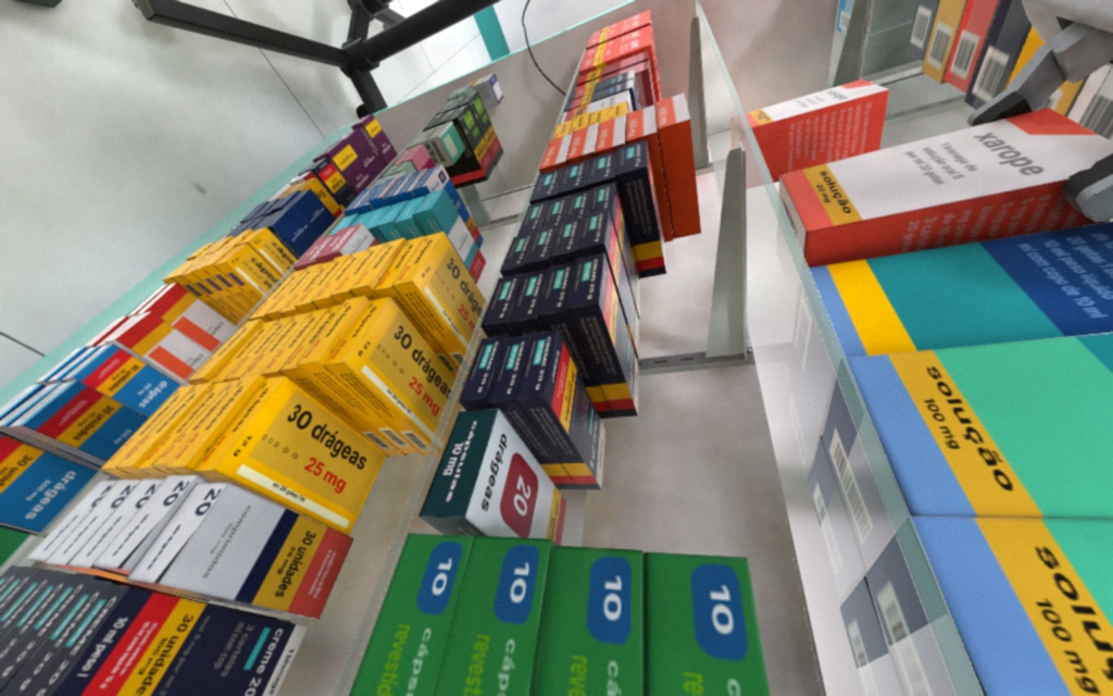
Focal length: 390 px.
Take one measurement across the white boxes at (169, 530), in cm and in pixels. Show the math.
Physical span ≈ 19.2 cm
Endpoints: (74, 507), (338, 572)
Apparent span = √((338 - 74)² + (572 - 507)²) = 272 px
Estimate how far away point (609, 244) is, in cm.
26.9
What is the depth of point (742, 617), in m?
0.121
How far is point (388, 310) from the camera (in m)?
0.348
